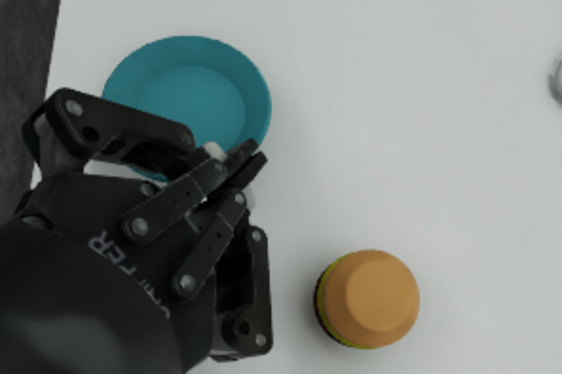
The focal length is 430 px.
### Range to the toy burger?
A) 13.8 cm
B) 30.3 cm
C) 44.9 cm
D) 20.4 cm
D) 20.4 cm

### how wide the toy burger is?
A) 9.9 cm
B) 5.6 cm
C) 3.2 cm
B) 5.6 cm

